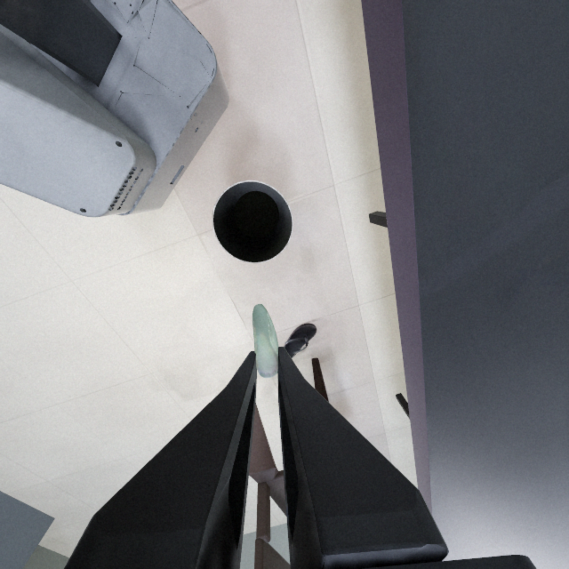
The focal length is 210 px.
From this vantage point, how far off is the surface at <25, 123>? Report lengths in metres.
0.370 metres or so.
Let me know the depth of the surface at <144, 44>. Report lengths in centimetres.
Depth: 47.0 centimetres.
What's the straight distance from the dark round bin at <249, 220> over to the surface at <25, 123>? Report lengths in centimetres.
It comes to 59.5 centimetres.
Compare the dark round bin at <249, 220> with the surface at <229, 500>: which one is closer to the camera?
The surface at <229, 500>, it seems.
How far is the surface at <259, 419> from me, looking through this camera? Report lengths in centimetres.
About 102.1 centimetres from the camera.
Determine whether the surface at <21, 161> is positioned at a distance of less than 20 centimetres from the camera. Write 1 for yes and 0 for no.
0
